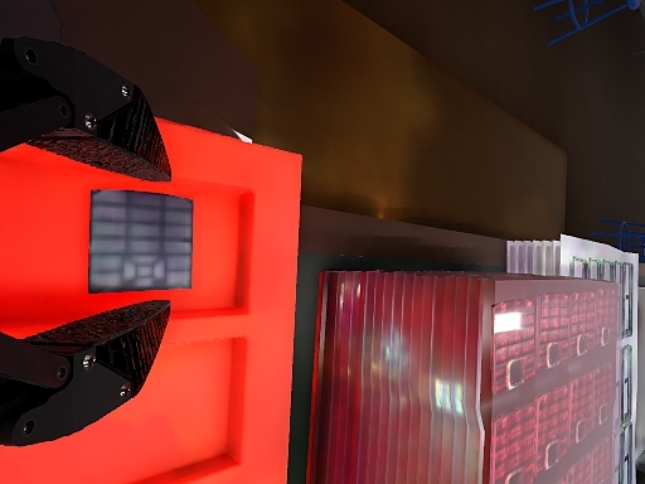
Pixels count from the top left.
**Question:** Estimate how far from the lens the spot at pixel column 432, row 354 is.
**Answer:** Estimated at 22.6 cm.

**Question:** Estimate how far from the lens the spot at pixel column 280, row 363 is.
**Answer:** Estimated at 24.1 cm.

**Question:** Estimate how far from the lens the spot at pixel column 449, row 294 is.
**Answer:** Estimated at 22.2 cm.

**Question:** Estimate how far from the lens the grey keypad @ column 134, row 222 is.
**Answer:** Estimated at 19.8 cm.

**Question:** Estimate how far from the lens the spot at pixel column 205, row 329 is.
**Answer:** Estimated at 21.0 cm.

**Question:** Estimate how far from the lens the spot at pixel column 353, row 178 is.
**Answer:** Estimated at 140.9 cm.

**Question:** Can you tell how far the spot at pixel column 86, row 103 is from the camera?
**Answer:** It's roughly 11.8 cm from the lens.

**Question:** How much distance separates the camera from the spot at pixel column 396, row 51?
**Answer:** The camera is 156.5 cm from the spot at pixel column 396, row 51.

